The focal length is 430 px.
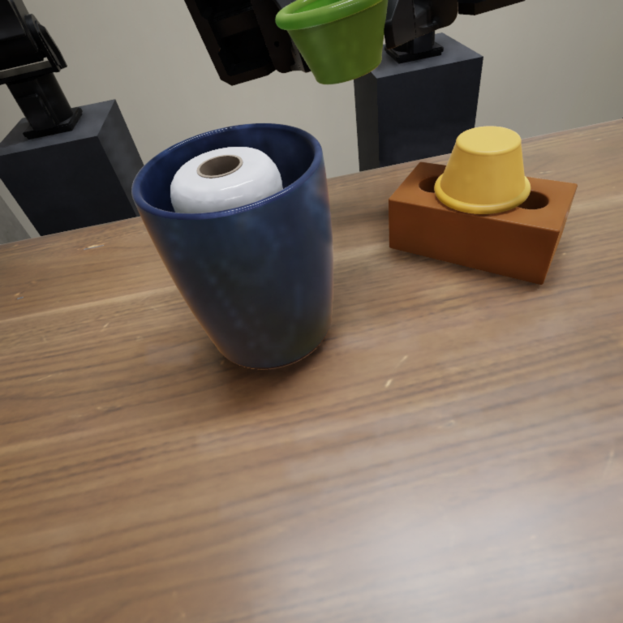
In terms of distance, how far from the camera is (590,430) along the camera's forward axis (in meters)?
0.190

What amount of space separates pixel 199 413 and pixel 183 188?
0.114m

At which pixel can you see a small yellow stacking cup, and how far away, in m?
[477, 186], 0.241 m

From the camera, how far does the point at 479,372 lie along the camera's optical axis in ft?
0.717

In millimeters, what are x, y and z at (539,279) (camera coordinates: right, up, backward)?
(133, 19, -253)

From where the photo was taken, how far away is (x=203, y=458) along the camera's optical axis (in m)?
0.206

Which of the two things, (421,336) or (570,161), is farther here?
(570,161)

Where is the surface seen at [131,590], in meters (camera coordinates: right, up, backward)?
(-0.071, -0.110, -0.170)

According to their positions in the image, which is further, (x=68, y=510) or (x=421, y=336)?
(x=421, y=336)

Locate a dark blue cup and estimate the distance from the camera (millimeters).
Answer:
(230, 259), 170 millimeters

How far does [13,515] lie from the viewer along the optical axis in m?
0.199

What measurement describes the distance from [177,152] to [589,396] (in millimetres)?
226

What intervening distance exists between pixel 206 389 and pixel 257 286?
0.270 ft

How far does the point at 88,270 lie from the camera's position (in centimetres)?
33.1

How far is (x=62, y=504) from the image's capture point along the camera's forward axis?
7.85 inches

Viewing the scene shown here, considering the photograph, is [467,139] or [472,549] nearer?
[472,549]

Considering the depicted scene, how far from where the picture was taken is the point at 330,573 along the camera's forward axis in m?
0.165

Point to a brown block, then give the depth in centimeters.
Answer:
[500, 238], 24.9 centimeters

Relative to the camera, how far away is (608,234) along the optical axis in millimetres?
278

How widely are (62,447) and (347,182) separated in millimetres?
282
